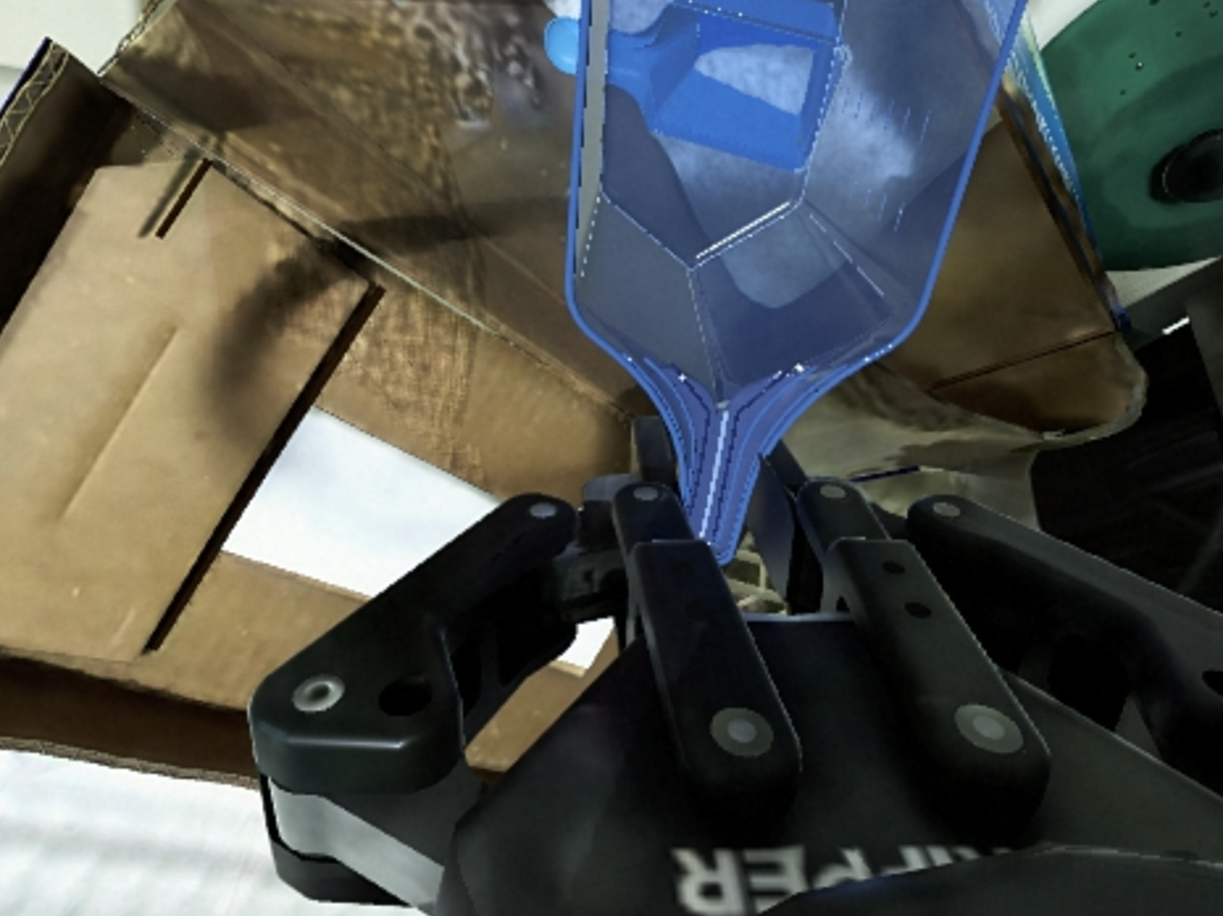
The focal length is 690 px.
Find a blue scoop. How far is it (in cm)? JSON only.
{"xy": [721, 159], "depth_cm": 17.5}
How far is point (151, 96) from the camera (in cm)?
16.6
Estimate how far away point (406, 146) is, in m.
0.234
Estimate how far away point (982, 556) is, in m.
0.112
